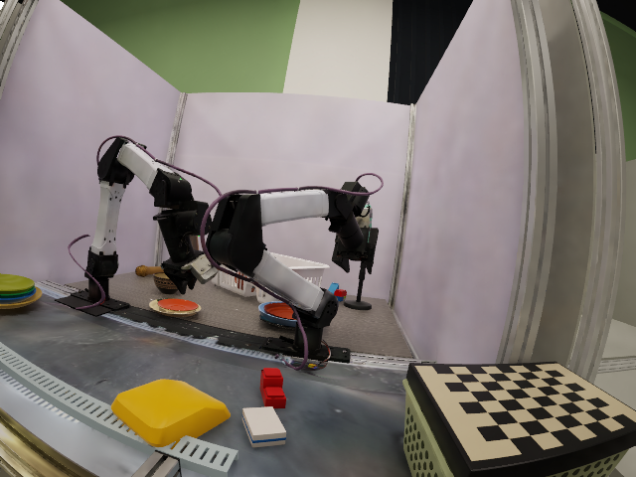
Let me know how far beyond the chess board at pixel (576, 419) the white box at pixel (265, 429) sits along the viewing direction. Round it. 14 cm
Depth reading at the orange-red saucer at pixel (170, 303)? Round it. 86 cm
Find the real distance, not the image one, between the orange-red saucer at pixel (170, 303) and the red step-shaped block at pixel (275, 380). Round it. 54 cm
Need the closer of the lime plate at pixel (13, 285) and the red step-shaped block at pixel (275, 380) to the camera. the red step-shaped block
Quick one: depth of the spot at pixel (409, 282)? Round it. 118 cm
What is the range offset of the black microphone stand at pixel (366, 306) behind the spot at pixel (244, 251)? Round it. 67 cm
